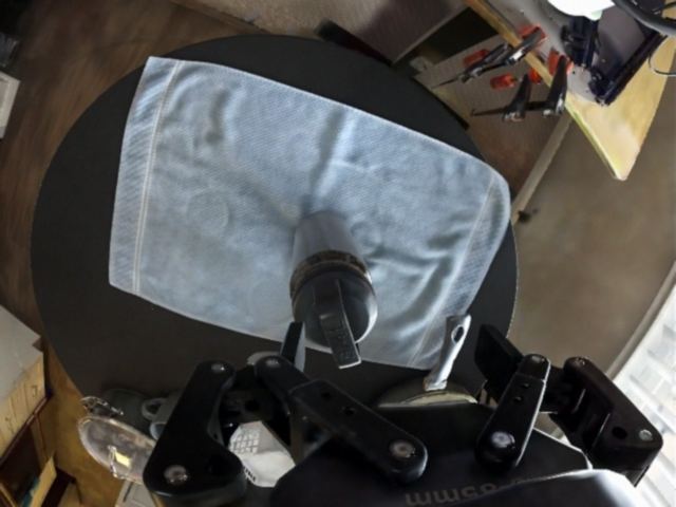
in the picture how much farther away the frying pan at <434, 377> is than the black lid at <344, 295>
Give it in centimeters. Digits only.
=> 29
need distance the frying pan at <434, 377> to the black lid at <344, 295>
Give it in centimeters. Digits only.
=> 39
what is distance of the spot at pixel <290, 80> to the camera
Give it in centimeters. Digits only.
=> 43
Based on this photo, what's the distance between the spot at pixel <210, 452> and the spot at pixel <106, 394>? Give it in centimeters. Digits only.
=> 75
